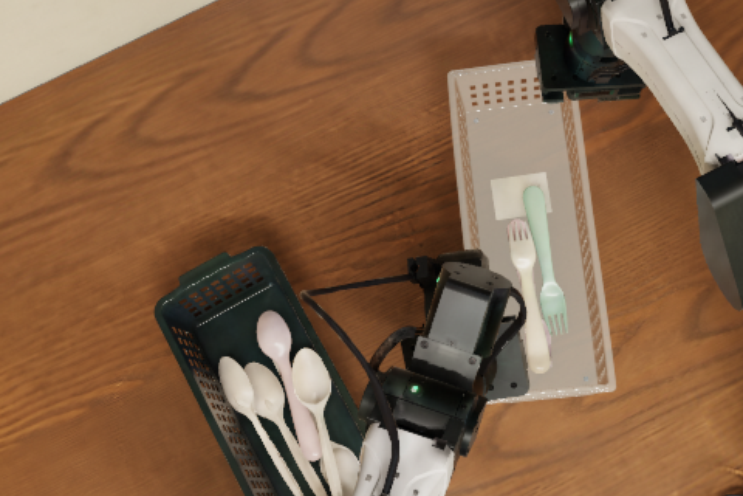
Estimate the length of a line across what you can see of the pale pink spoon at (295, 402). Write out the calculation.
Real size ≈ 16.0 cm
Endpoints: (265, 311), (314, 460)
Size in pixels = sqrt((314 - 265)^2 + (460 - 311)^2) = 157 px
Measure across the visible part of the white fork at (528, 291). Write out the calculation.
Real size ≈ 13.7 cm
Endpoints: (520, 240), (542, 373)
Size in pixels = sqrt((542 - 520)^2 + (373 - 240)^2) = 135 px
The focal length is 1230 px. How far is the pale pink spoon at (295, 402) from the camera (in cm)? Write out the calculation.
Distance = focal length * real size / size in pixels = 1230 * 16.0 / 157 = 125.4 cm
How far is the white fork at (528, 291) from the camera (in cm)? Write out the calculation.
Distance = focal length * real size / size in pixels = 1230 * 13.7 / 135 = 124.8 cm
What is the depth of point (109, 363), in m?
1.26
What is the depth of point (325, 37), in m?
1.35
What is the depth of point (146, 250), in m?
1.29
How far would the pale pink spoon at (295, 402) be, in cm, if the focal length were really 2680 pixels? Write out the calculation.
Distance = focal length * real size / size in pixels = 2680 * 16.0 / 157 = 273.1 cm
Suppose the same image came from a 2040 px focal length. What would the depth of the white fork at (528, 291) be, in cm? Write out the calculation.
Distance = focal length * real size / size in pixels = 2040 * 13.7 / 135 = 207.0 cm
